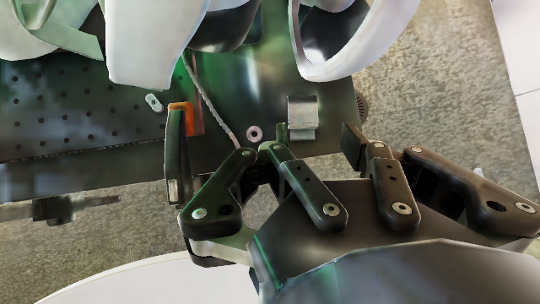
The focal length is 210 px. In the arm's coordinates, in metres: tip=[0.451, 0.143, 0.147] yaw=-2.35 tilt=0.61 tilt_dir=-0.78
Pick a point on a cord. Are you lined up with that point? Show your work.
Cord: pixel (234, 141)
Spot straight below the gripper: (300, 143)
Offset right in the picture ~ -0.069 m
Offset up in the picture ~ -0.001 m
Picture right, in the arm's axes = (cos(yaw), sin(yaw)) = (cos(-2.35), sin(-2.35)) = (-0.703, -0.711)
Picture up, in the arm's axes = (-sin(yaw), cos(yaw)) = (0.711, -0.703)
Move = offset right * picture right + offset up * picture up = -0.069 * (-0.703, -0.711) + (-0.001) * (0.711, -0.703) = (0.048, 0.050) m
Goal = tip + move = (0.451, 0.143) + (0.048, 0.050) = (0.499, 0.193) m
Length of the move = sqrt(0.048**2 + 0.050**2) = 0.069 m
Lined up (within 0.02 m)? 0.069 >= 0.02, so no
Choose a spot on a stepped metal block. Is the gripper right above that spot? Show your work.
Stepped metal block: pixel (301, 119)
Spot straight below the gripper: (300, 143)
Offset right in the picture ~ 0.000 m
Offset up in the picture ~ 0.024 m
Picture right, in the arm's axes = (cos(yaw), sin(yaw)) = (cos(-2.35), sin(-2.35)) = (-0.703, -0.711)
Picture up, in the arm's axes = (-sin(yaw), cos(yaw)) = (0.711, -0.703)
Move = offset right * picture right + offset up * picture up = 0.000 * (-0.703, -0.711) + 0.024 * (0.711, -0.703) = (0.017, -0.017) m
Goal = tip + move = (0.451, 0.143) + (0.017, -0.017) = (0.468, 0.126) m
Length of the move = sqrt(0.017**2 + (-0.017)**2) = 0.024 m
Lined up (within 0.02 m)? 0.024 >= 0.02, so no
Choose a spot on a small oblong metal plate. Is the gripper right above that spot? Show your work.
Small oblong metal plate: pixel (159, 107)
Spot straight below the gripper: (300, 143)
Offset right in the picture ~ -0.150 m
Offset up in the picture ~ 0.036 m
Picture right, in the arm's axes = (cos(yaw), sin(yaw)) = (cos(-2.35), sin(-2.35)) = (-0.703, -0.711)
Picture up, in the arm's axes = (-sin(yaw), cos(yaw)) = (0.711, -0.703)
Move = offset right * picture right + offset up * picture up = -0.150 * (-0.703, -0.711) + 0.036 * (0.711, -0.703) = (0.131, 0.081) m
Goal = tip + move = (0.451, 0.143) + (0.131, 0.081) = (0.582, 0.224) m
Length of the move = sqrt(0.131**2 + 0.081**2) = 0.154 m
Lined up (within 0.02 m)? 0.154 >= 0.02, so no
